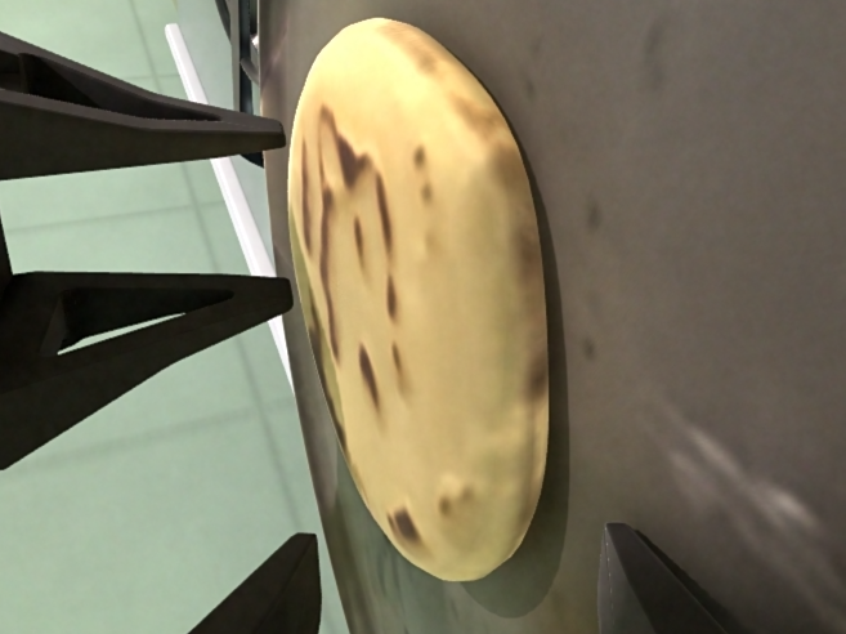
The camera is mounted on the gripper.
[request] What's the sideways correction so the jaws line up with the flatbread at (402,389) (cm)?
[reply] 1.1 centimetres to the left.
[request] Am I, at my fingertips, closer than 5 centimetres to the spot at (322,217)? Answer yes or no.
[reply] No.
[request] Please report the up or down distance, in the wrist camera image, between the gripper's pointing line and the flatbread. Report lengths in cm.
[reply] 0.9 centimetres up.
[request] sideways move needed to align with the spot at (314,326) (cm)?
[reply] 3.7 centimetres to the left.
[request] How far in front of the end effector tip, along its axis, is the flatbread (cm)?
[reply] 3.0 centimetres.
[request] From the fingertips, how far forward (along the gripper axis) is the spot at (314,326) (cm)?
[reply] 7.9 centimetres.
